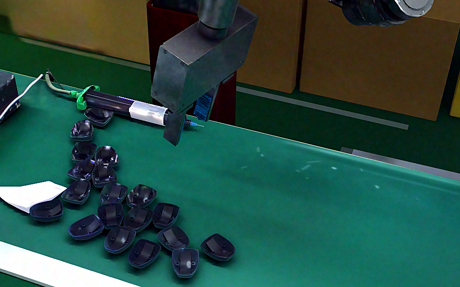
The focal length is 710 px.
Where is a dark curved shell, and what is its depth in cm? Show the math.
Location: (84, 151)
Endpoints: (71, 150), (93, 155)
Size in the image = sqrt((93 - 71)^2 + (155 - 150)^2) = 23 px
Physical size ≈ 3.6 cm
Distance from the camera = focal length * physical size / size in the image = 710 * 3.6 / 23 = 111.1 cm
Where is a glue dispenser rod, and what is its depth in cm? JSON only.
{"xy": [85, 97], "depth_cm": 116.7}
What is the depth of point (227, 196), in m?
1.020
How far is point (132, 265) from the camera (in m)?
0.900
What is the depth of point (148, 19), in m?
1.305
